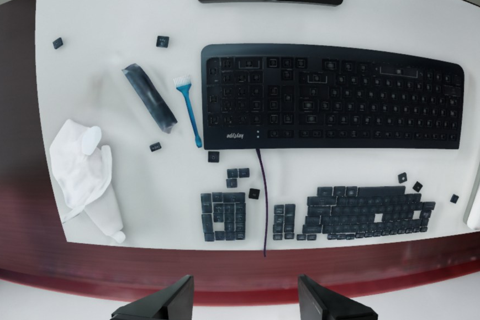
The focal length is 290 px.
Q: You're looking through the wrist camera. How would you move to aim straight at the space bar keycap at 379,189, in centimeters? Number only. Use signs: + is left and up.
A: -21.2, +7.1
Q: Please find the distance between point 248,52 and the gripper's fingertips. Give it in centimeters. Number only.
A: 29.8
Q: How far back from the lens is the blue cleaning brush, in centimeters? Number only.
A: 38.2
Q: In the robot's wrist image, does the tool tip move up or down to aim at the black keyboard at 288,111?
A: up
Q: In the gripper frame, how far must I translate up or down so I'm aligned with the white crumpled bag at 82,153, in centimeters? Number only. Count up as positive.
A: +12.5
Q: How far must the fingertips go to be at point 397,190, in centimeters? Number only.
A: 35.5
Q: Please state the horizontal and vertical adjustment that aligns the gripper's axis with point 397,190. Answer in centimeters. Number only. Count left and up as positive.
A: -25.0, +7.0
